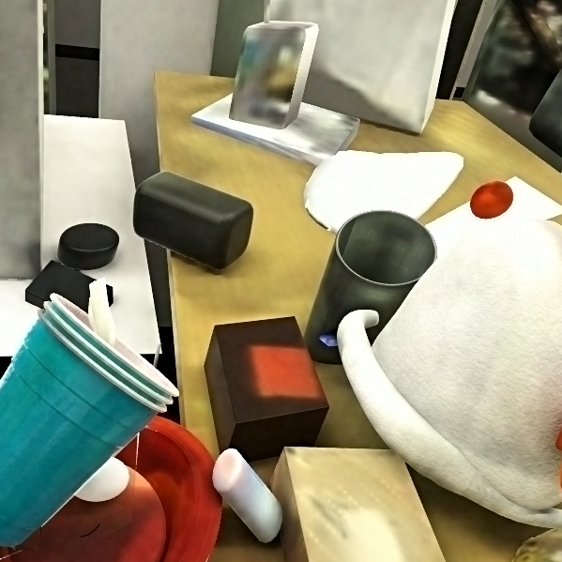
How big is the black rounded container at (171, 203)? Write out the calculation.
Real size ≈ 13.8 cm
Edges: (134, 197), (248, 241)
Size in pixels = √((248 − 134)² + (241 − 197)²) = 122 px
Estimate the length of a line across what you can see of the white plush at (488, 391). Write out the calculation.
Real size ≈ 19.6 cm
Edges: (480, 226), (494, 512)
Size in pixels = √((494 − 480)² + (512 − 226)²) = 286 px
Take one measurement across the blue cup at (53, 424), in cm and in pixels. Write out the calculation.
Real size ≈ 7.5 cm
Edges: (5, 372), (96, 471)
Size in pixels = √((96 − 5)² + (471 − 372)²) = 134 px
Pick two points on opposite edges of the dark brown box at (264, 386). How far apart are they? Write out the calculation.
Real size ≈ 9.3 cm
Edges: (209, 397), (318, 377)
Size in pixels = √((318 − 209)² + (397 − 377)²) = 111 px
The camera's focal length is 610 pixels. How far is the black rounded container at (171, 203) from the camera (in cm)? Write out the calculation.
Depth = focal length × real size ÷ size in pixels = 610 × 13.8 ÷ 122 = 69.0 cm
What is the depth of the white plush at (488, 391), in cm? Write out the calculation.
Depth = focal length × real size ÷ size in pixels = 610 × 19.6 ÷ 286 = 41.8 cm
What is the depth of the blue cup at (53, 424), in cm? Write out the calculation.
Depth = focal length × real size ÷ size in pixels = 610 × 7.5 ÷ 134 = 34.1 cm
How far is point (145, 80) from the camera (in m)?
1.346
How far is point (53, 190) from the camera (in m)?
1.030
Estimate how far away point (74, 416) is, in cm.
31.9
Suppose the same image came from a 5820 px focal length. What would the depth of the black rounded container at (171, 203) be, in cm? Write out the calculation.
Depth = focal length × real size ÷ size in pixels = 5820 × 13.8 ÷ 122 = 658.3 cm
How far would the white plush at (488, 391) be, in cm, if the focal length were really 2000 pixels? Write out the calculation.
Depth = focal length × real size ÷ size in pixels = 2000 × 19.6 ÷ 286 = 137.1 cm
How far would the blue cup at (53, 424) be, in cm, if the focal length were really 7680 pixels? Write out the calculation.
Depth = focal length × real size ÷ size in pixels = 7680 × 7.5 ÷ 134 = 429.9 cm
